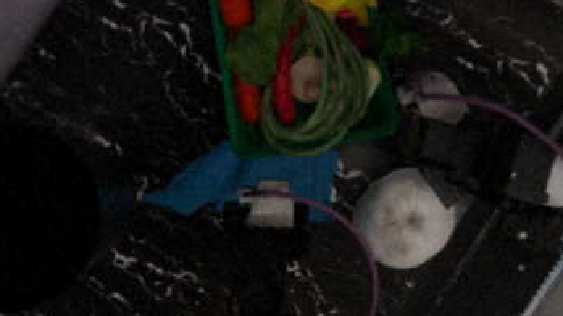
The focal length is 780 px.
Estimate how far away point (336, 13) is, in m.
1.18
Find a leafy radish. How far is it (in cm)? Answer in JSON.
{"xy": [394, 21], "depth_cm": 112.2}
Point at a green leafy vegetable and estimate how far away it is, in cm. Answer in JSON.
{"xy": [273, 12], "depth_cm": 113.5}
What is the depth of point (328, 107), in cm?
110.9
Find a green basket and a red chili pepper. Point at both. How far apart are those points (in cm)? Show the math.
Green basket: at (236, 128), depth ≈ 114.1 cm
Red chili pepper: at (281, 78), depth ≈ 113.0 cm
Gap across the image ≈ 9.9 cm
Depth gap = 114.1 - 113.0 = 1.1 cm
Straight-line distance = √(gap across the image² + depth gap²) = √(9.9² + 1.1²) = 10.0 cm
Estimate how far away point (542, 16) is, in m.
1.20
